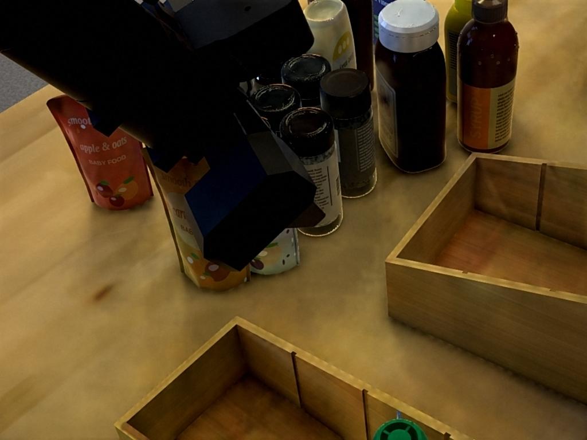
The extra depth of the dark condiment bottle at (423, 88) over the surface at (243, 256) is 35.5 cm.
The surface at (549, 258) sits 77.2 cm from the camera.
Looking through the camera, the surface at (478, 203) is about 81.5 cm away.
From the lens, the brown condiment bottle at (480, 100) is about 83.4 cm away.
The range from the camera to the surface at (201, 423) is 69.4 cm.
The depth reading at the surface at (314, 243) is 82.4 cm.
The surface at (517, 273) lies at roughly 76.4 cm from the camera.
